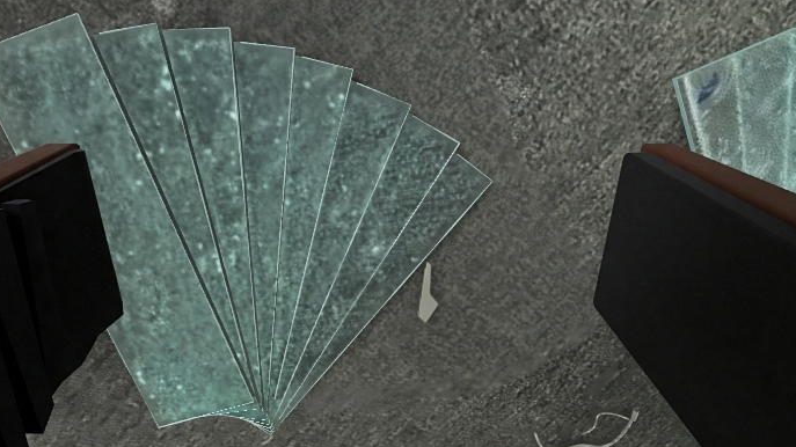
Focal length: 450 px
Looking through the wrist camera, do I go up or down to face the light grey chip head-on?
down
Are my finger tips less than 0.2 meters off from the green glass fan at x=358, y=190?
yep
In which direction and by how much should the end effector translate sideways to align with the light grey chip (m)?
right: 0.027 meters
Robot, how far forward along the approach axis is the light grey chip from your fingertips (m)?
0.095 meters
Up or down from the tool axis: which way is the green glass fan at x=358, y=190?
down
